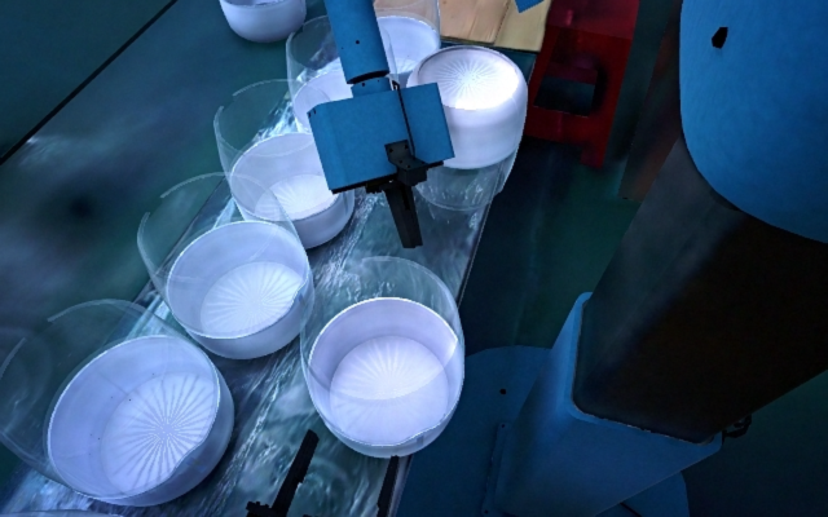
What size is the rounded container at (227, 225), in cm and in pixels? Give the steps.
Actual size ≈ 21.5 cm
Edges: (177, 183), (283, 347)
Apparent size = √((283 − 177)² + (347 − 183)²) = 195 px
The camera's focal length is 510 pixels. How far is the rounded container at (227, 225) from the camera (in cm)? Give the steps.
Depth = focal length × actual size ÷ apparent size = 510 × 21.5 ÷ 195 = 56.2 cm
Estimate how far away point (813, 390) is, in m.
1.34
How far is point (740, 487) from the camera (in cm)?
121.3
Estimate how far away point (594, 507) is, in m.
0.71
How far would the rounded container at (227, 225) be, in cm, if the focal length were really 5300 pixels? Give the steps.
Depth = focal length × actual size ÷ apparent size = 5300 × 21.5 ÷ 195 = 584.4 cm
